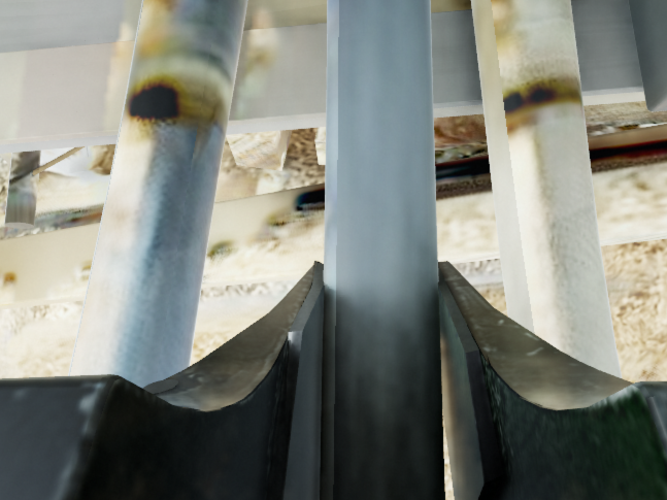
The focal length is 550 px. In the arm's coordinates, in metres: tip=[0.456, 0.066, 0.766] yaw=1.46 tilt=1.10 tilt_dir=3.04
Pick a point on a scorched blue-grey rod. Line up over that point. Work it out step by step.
Scorched blue-grey rod: at (166, 209)
Going straight down, the gripper lands at: (394, 319)
Error right in the picture ≈ -0.065 m
Error up in the picture ≈ 0.019 m
Picture right, in the arm's axes = (cos(yaw), sin(yaw)) = (cos(1.46), sin(1.46)) = (0.111, 0.994)
Picture up, in the arm's axes = (-sin(yaw), cos(yaw)) = (-0.994, 0.111)
Move = error right × picture right + error up × picture up = -0.065 × (0.111, 0.994) + 0.019 × (-0.994, 0.111) = (-0.026, -0.063) m
New position = tip + move = (0.456, 0.066) + (-0.026, -0.063) = (0.430, 0.003) m
Length of the move = √((-0.026)² + (-0.063)²) = 0.068 m
Already lined up (within 0.02 m)? 0.068 ≥ 0.02, so no
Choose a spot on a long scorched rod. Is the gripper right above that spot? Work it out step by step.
Long scorched rod: at (560, 232)
Going straight down, the gripper lands at: (394, 319)
Error right in the picture ≈ 0.059 m
Error up in the picture ≈ 0.012 m
Picture right, in the arm's axes = (cos(yaw), sin(yaw)) = (cos(1.46), sin(1.46)) = (0.111, 0.994)
Picture up, in the arm's axes = (-sin(yaw), cos(yaw)) = (-0.994, 0.111)
Move = error right × picture right + error up × picture up = 0.059 × (0.111, 0.994) + 0.012 × (-0.994, 0.111) = (-0.005, 0.060) m
New position = tip + move = (0.456, 0.066) + (-0.005, 0.060) = (0.451, 0.126) m
Length of the move = √((-0.005)² + 0.060²) = 0.060 m
Lined up (within 0.02 m)? 0.060 ≥ 0.02, so no
